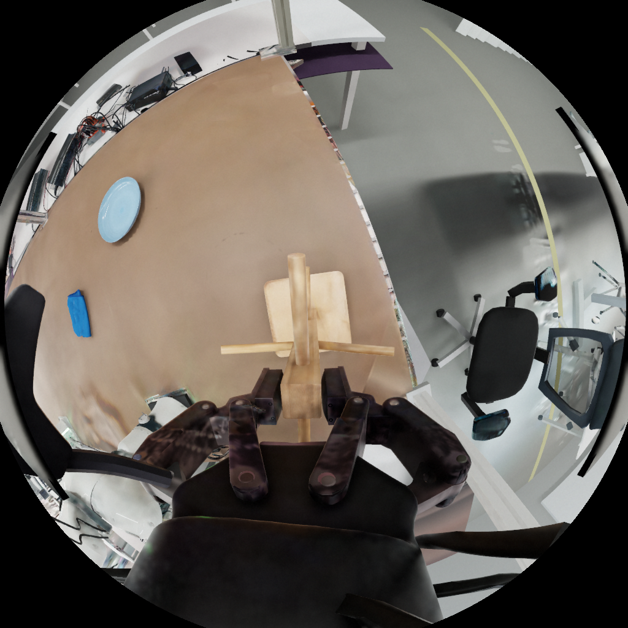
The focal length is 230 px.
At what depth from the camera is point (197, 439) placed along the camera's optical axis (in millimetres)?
92

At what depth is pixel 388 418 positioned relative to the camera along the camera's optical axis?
0.101 meters

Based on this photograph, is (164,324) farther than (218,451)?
No

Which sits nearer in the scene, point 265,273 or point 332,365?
point 265,273

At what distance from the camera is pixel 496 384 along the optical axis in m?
0.839

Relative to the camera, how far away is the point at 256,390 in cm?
13.4

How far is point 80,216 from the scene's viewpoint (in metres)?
0.452

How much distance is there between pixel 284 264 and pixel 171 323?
330mm

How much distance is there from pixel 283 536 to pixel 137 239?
2.291ft

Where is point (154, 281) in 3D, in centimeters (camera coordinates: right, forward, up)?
(-41.4, 49.2, 8.5)

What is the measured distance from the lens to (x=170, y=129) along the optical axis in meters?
0.419

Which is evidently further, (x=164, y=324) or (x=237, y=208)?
(x=164, y=324)

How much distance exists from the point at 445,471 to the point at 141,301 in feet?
2.254

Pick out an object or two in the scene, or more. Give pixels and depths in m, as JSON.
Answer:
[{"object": "light wooden mug rack", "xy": [319, 314], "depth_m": 0.455}, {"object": "office chair", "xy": [500, 334], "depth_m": 0.798}, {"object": "blue cloth", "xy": [78, 328], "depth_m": 0.493}]

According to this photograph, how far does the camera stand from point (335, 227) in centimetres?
47.2

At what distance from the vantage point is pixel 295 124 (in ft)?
1.404

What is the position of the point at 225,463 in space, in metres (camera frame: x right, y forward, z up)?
(-0.034, 0.070, -0.057)

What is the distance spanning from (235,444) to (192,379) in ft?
1.836
